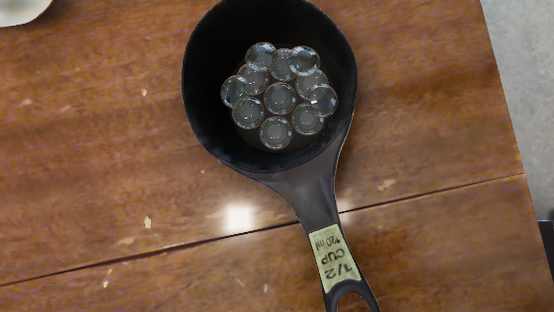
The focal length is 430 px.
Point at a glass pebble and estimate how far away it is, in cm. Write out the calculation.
Location: (276, 102)
Endpoints: (272, 83), (287, 113)
Size in the image = √((287 − 272)² + (113 − 83)²) = 34 px
Actual size ≈ 1.7 cm
Distance from the camera = focal length × actual size ÷ size in the image = 430 × 1.7 ÷ 34 = 21.5 cm
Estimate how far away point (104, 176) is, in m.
0.237
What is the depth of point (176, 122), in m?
0.237
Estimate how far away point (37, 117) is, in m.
0.241
